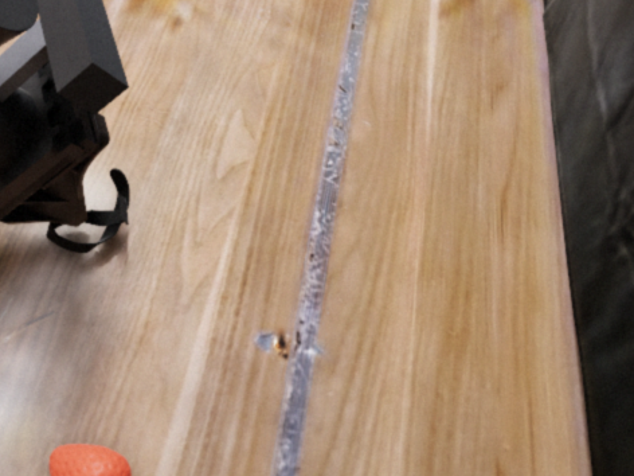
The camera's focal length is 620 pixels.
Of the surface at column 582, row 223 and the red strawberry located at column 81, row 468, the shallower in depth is the red strawberry located at column 81, row 468.
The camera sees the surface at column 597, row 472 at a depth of 20.5 inches.
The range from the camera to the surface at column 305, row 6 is 29.0 inches.
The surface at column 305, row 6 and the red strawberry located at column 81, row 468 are 22.6 inches apart.
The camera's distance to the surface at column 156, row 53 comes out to 24.0 inches.
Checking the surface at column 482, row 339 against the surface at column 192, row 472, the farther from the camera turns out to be the surface at column 482, row 339.
